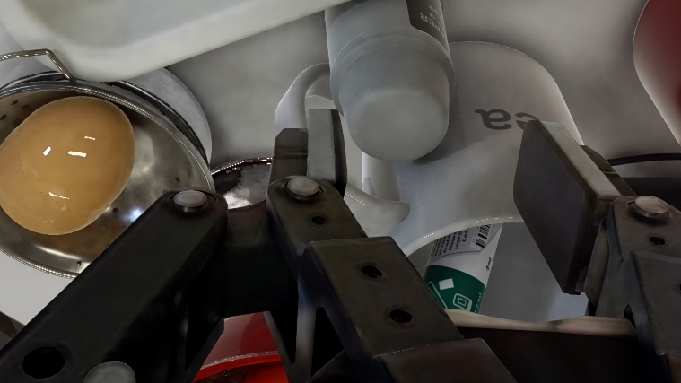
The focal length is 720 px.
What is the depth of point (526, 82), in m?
0.251
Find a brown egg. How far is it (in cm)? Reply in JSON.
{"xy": [42, 194], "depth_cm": 25.1}
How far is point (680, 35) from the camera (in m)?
0.231
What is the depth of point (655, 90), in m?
0.248
